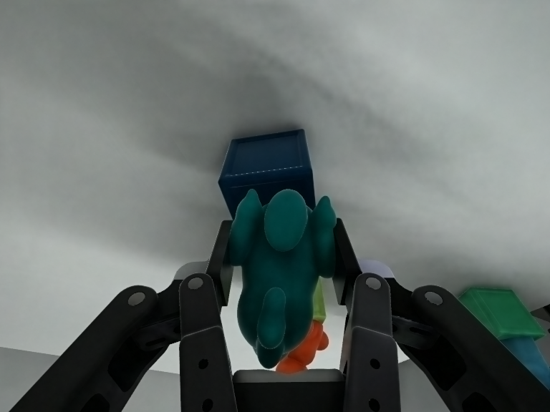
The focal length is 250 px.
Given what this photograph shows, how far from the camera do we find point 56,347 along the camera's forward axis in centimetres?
46.4

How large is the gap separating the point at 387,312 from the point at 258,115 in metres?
0.140

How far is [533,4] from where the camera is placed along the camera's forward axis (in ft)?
0.425

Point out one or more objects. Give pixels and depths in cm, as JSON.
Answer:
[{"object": "teal toy animal", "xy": [277, 290], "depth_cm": 9.4}]

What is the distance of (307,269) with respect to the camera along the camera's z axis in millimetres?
109

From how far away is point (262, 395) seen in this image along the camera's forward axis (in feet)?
0.207

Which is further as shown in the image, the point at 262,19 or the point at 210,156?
the point at 210,156

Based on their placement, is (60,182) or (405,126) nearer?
(405,126)

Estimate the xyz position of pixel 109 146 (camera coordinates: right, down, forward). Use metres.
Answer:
(-0.124, -0.044, 0.187)

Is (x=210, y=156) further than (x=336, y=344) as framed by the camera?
No

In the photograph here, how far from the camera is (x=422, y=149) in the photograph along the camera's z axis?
0.185 m

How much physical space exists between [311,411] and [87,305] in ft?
1.352

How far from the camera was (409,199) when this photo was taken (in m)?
0.217

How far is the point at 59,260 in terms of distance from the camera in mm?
283

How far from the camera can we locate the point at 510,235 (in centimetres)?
24.6

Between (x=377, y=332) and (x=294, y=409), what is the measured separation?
1.16 inches

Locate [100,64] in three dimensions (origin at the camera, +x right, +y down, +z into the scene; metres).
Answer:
(-0.105, -0.086, 0.151)

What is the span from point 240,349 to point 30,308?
32.8cm
